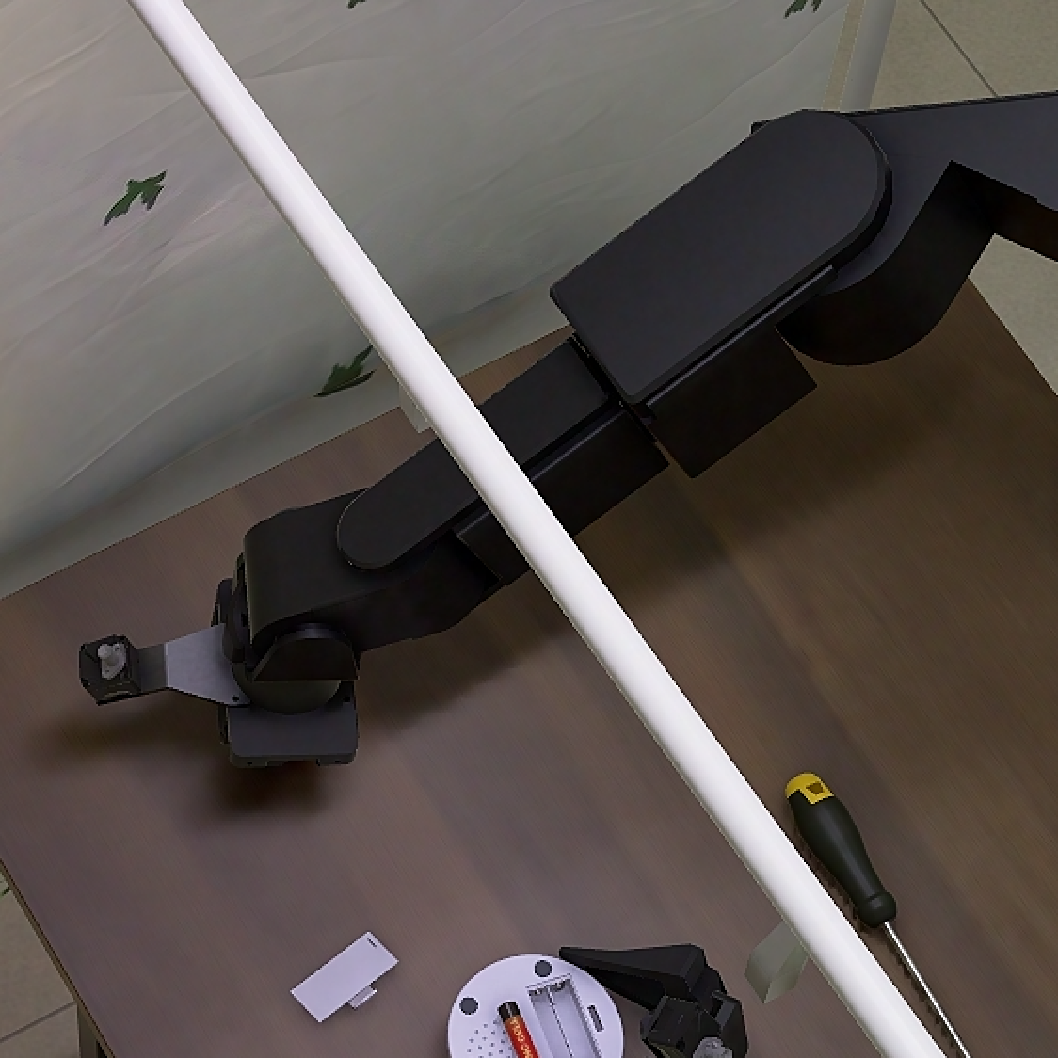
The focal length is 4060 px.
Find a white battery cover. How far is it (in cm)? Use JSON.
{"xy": [336, 981], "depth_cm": 209.8}
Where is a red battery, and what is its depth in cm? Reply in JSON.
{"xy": [531, 1055], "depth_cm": 202.9}
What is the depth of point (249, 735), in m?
2.05
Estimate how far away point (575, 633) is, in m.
2.20
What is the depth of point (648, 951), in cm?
203.1
